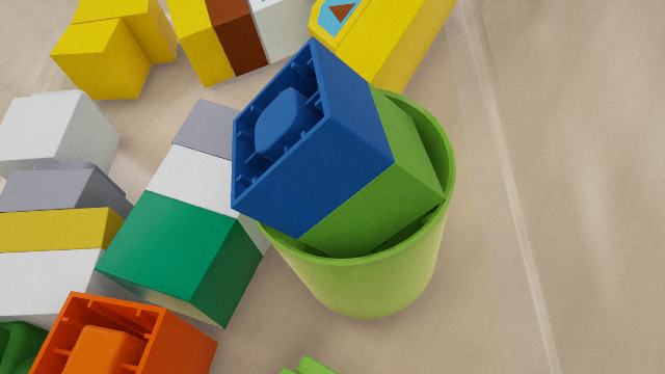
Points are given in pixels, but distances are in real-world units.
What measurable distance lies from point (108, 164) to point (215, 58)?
69mm

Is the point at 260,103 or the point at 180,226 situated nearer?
the point at 260,103

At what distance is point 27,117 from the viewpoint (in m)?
0.19

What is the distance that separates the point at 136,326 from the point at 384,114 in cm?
10.8

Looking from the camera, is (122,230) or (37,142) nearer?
(122,230)

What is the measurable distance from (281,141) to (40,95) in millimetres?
157

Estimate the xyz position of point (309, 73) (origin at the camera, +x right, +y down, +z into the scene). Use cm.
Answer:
(-0.6, -2.8, 11.2)

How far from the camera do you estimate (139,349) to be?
0.421 feet

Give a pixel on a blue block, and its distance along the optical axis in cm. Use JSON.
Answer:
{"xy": [310, 147], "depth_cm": 8.9}

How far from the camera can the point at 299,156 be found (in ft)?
0.30

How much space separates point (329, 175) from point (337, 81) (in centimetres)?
2.1

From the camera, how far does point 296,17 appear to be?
0.698 ft

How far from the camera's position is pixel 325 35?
18.5 cm

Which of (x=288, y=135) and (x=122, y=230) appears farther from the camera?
(x=122, y=230)

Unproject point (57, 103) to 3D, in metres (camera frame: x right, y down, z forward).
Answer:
(-0.115, -0.035, 0.189)

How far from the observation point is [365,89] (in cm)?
11.1

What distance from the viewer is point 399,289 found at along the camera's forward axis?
129 millimetres

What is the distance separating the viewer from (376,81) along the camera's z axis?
6.80 inches
